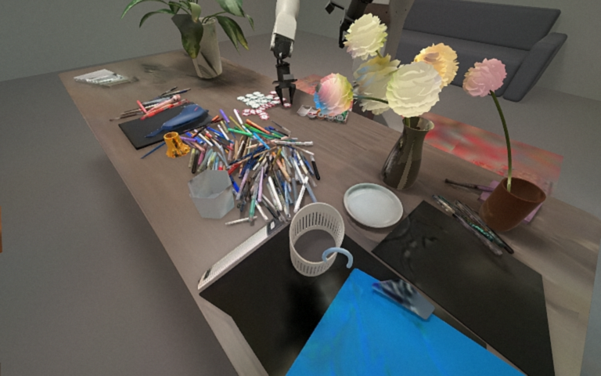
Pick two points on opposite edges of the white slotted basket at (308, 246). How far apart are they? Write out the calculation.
Real span: about 14.8 cm
Edge pixels: (309, 204), (324, 271)
Apparent span = sqrt((324 - 309)^2 + (271 - 204)^2) = 69 px
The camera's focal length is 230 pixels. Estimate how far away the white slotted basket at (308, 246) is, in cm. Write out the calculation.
Distance from the camera = focal length * real span / apparent span = 230 * 14.8 / 69 = 49.3 cm
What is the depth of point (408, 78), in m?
0.453
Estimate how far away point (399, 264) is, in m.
0.518
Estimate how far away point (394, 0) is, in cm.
107.8
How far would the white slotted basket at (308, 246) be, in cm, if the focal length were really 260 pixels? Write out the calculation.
Distance from the camera = focal length * real span / apparent span = 260 * 14.8 / 69 = 55.8 cm
